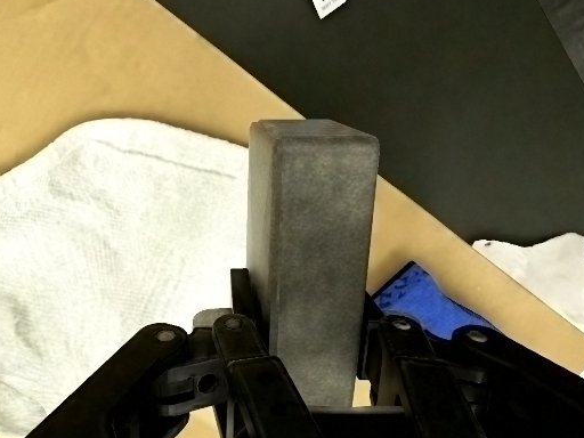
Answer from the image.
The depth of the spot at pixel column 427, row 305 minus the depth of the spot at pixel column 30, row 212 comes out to 7 cm.
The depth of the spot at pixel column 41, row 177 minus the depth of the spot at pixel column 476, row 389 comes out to 11 cm.
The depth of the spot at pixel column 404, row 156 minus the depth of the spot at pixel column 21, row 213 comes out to 34 cm.
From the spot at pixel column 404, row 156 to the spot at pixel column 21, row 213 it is 45 cm.
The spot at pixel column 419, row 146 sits 57 cm from the camera.
